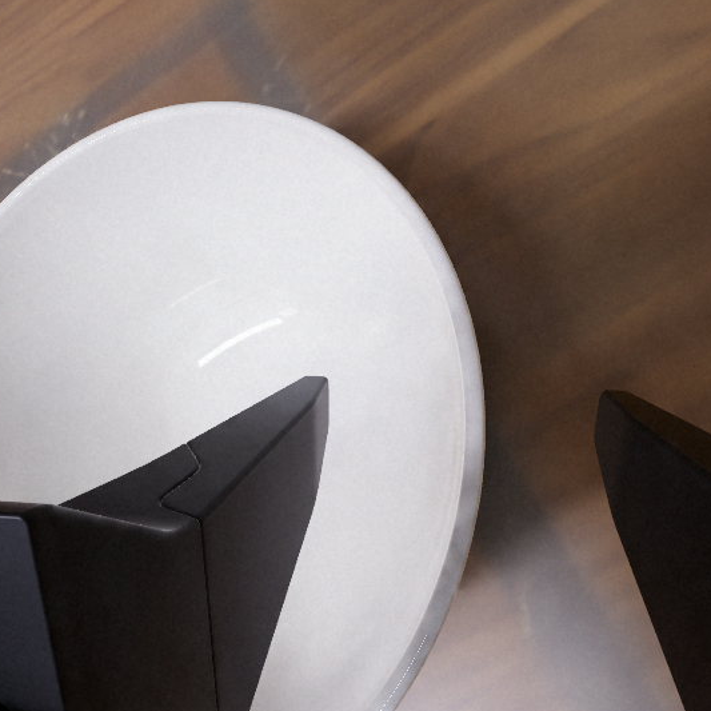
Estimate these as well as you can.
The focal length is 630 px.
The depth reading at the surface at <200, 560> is 6.3 cm.
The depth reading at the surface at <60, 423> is 17.8 cm.
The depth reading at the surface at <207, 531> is 6.4 cm.
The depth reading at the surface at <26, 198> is 15.1 cm.
